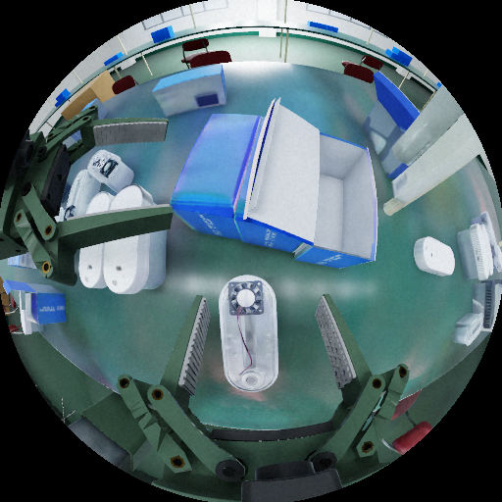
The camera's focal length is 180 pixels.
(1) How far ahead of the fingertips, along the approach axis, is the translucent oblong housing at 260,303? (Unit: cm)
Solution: I'd say 3.8 cm.
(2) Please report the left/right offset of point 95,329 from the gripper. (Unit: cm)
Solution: Probably 36.4 cm left.
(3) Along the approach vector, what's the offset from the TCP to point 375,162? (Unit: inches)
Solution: Roughly 10.3 in ahead of the tips.
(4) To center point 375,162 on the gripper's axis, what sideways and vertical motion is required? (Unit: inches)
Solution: The sideways and vertical offset from the gripper's axis to point 375,162 is 11.1 in right and 5.5 in up.
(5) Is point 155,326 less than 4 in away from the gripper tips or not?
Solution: Nope.
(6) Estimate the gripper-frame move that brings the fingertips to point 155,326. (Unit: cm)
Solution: Go 17.9 cm left, 14.3 cm down and 6.0 cm forward.
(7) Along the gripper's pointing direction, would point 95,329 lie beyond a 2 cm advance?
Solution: Yep.
